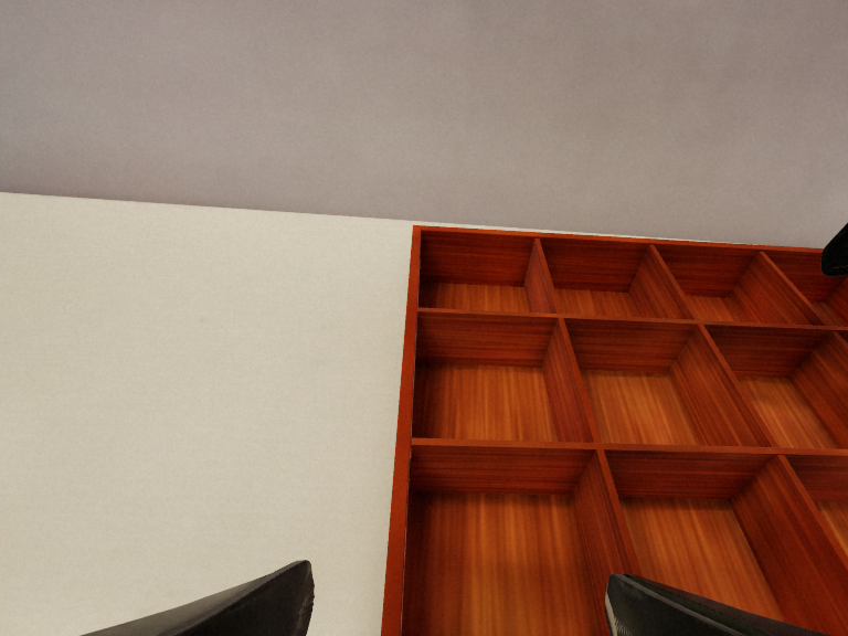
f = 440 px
gripper-frame offset to point (406, 6)?
a. right: 1.3 inches, up: 7.1 inches, forward: 11.7 inches
b. left: 1.3 inches, up: 7.1 inches, forward: 11.7 inches
c. right: 1.3 inches, down: 7.1 inches, forward: 11.7 inches
d. left: 1.3 inches, down: 7.1 inches, forward: 11.7 inches
b
tool tip to point (414, 283), in tool frame
a. right: 0.9 inches, up: 0.4 inches, forward: 7.3 inches
b. left: 0.9 inches, up: 0.4 inches, forward: 7.3 inches
b
What's the forward offset of point (765, 401) from the fingertips along the tool axis?
a. 4.5 inches
b. 10.6 inches
c. 6.9 inches
c
Which way should the end effector shift to line up with point (765, 401), left or right?
a. left
b. right
b
